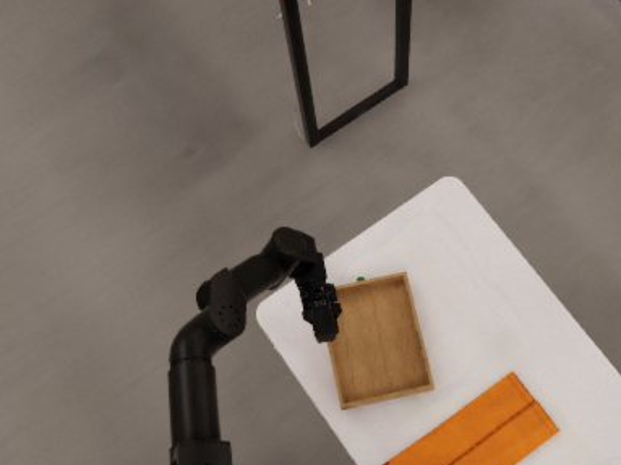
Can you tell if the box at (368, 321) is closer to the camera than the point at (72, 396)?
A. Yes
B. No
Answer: A
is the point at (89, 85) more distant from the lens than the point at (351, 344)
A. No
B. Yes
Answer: B
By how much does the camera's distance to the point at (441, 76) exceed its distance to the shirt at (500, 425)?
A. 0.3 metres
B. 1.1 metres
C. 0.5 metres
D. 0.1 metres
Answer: B
